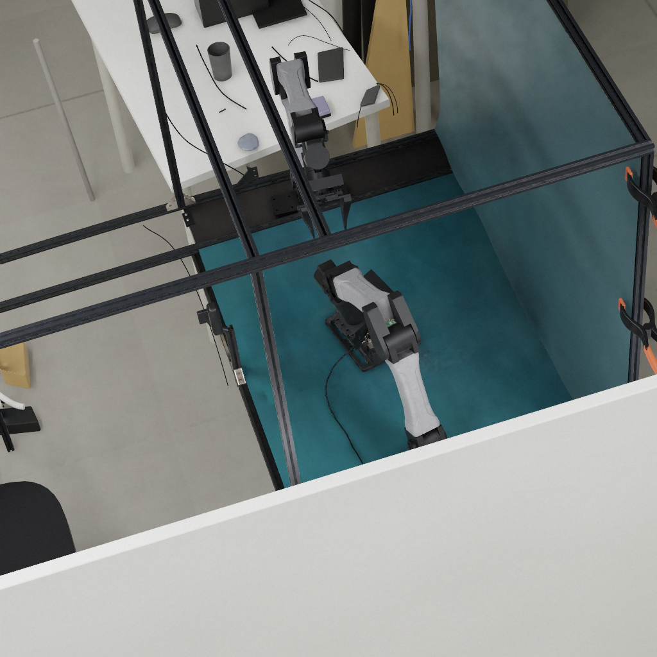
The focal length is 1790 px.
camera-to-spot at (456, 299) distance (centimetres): 437
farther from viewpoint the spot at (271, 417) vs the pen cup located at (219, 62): pen cup located at (219, 62)
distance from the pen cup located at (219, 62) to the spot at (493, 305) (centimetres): 114
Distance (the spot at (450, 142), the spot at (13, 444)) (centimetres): 155
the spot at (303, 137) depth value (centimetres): 417
